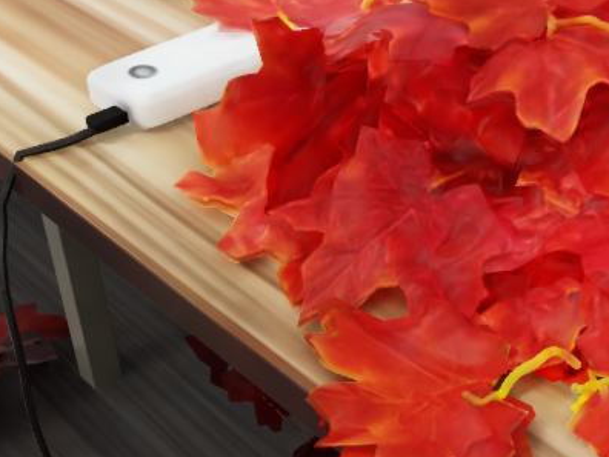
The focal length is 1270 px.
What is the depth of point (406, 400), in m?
0.588
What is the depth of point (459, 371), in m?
0.602
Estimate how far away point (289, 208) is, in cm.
69.2
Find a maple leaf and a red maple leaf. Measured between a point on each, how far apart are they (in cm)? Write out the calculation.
Maple leaf: at (399, 357), depth: about 61.5 cm
Red maple leaf: at (399, 230), depth: about 66.5 cm
Gap across the image: about 6.2 cm
Depth gap = 66.5 - 61.5 = 5.0 cm
Straight-line distance = sqrt(gap across the image^2 + depth gap^2) = sqrt(6.2^2 + 5.0^2) = 8.0 cm
